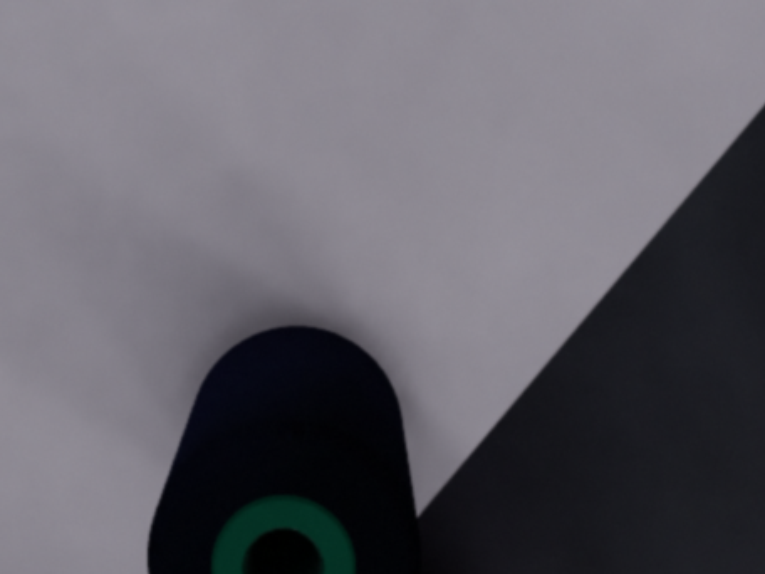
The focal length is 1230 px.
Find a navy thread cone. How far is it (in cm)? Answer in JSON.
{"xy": [296, 479], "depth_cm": 24.9}
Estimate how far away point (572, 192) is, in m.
0.364
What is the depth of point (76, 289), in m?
0.366
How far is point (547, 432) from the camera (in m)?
1.067
